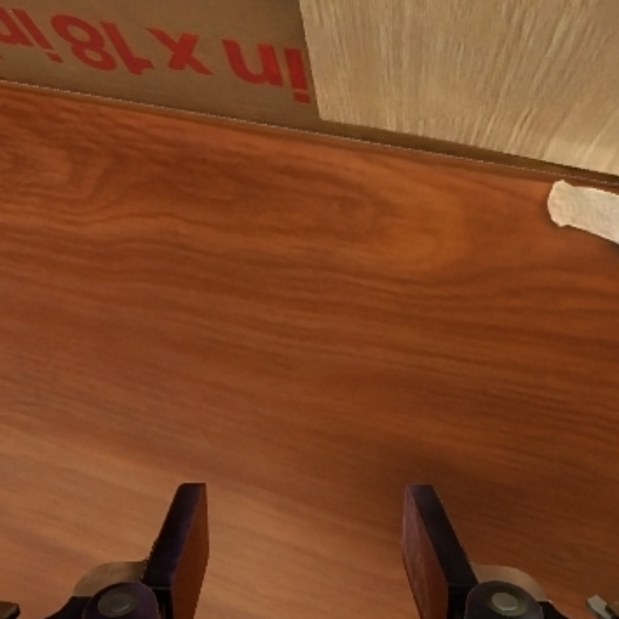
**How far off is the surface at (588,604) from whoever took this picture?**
9.3 centimeters

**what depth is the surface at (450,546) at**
10.9 centimeters

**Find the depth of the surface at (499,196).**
23.4 centimeters

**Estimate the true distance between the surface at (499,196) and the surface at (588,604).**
17.4 centimeters

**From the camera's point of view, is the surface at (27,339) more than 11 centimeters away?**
yes

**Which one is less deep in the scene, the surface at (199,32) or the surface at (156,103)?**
the surface at (199,32)

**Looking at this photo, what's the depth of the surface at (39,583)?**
21.6 centimeters

